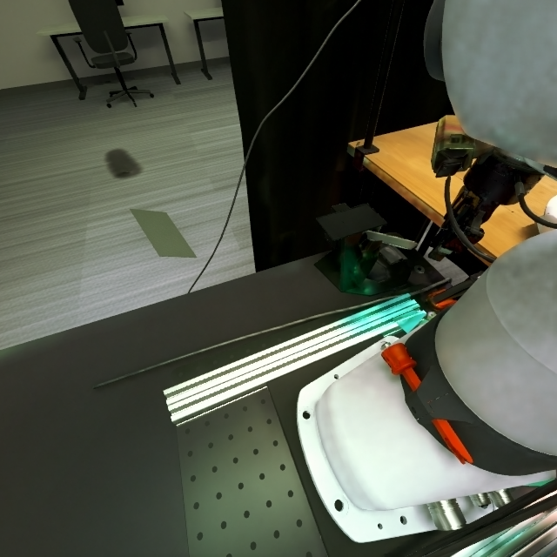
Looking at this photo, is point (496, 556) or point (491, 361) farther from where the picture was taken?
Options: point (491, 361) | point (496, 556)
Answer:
point (496, 556)
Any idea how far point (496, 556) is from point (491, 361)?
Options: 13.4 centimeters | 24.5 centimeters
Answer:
24.5 centimeters
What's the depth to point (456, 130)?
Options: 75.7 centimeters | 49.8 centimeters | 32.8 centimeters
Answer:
32.8 centimeters
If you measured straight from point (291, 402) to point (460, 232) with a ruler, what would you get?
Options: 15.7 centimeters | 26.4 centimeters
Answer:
26.4 centimeters
